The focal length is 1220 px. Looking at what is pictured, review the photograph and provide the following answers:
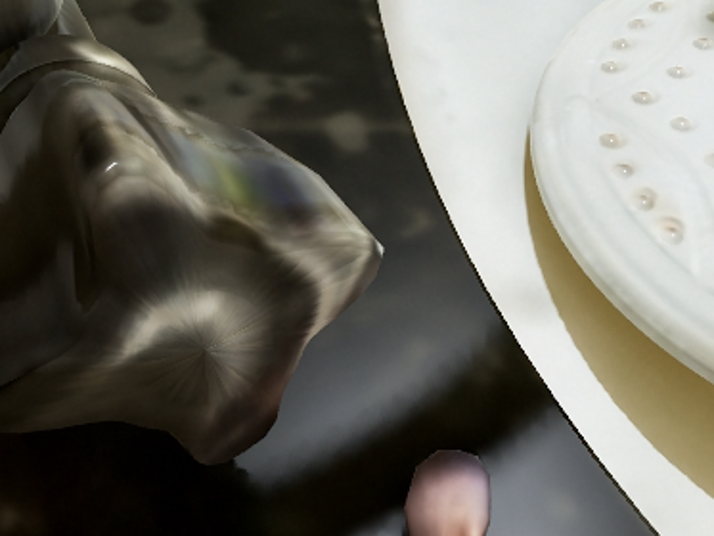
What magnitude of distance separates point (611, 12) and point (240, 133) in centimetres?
19.1

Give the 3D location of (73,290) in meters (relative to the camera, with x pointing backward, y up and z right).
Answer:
(-0.117, -0.002, -0.026)

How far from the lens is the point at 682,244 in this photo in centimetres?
24.5

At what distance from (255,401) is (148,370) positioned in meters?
0.016

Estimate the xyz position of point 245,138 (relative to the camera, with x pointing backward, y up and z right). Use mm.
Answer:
(-145, 15, -13)

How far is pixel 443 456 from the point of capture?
17.3 cm

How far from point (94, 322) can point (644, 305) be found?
0.480ft

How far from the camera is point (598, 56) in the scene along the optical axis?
296 millimetres

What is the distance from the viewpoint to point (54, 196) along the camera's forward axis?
4.94 inches

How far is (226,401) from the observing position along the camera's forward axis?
0.129 m

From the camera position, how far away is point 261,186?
0.441 feet

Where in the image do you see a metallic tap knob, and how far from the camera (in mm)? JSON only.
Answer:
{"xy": [98, 230], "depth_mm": 111}

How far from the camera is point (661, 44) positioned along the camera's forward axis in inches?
11.64

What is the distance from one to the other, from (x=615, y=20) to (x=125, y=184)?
22.4 cm

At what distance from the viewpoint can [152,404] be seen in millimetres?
125

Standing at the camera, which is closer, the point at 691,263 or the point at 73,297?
the point at 73,297

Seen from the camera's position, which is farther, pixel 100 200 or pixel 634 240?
pixel 634 240

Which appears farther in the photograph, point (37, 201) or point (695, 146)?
point (695, 146)
